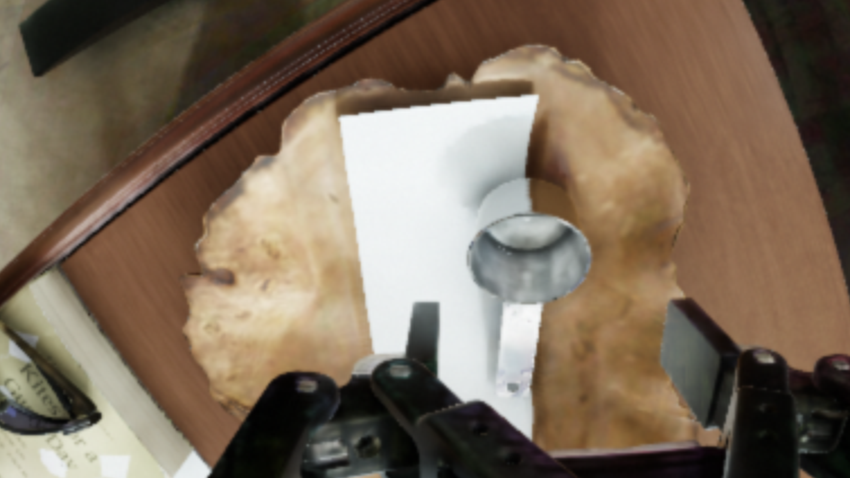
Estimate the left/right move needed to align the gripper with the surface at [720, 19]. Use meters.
It's 0.108 m right.
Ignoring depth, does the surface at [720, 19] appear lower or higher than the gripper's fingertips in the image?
The surface at [720, 19] is higher in the image.
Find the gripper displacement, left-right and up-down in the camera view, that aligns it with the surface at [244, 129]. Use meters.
Just 0.128 m left and 0.044 m up.
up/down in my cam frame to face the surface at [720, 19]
Up from the camera's view.
